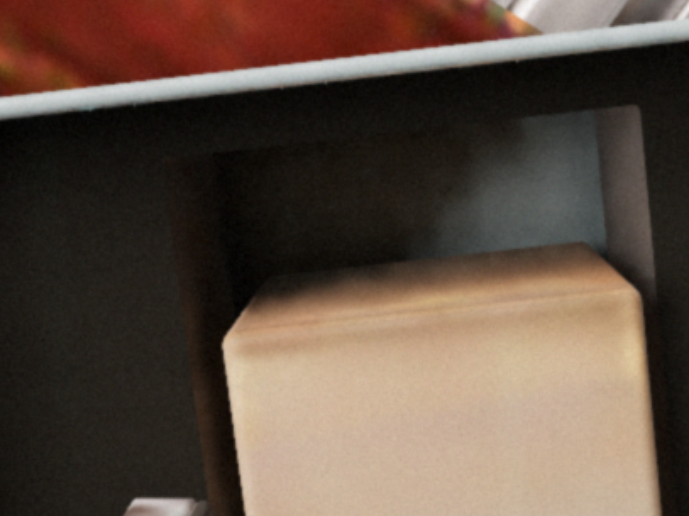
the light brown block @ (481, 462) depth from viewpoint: 0.198 m
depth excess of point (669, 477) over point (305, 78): 0.027 m
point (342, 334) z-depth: 0.196 m
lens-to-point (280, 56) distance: 0.254 m
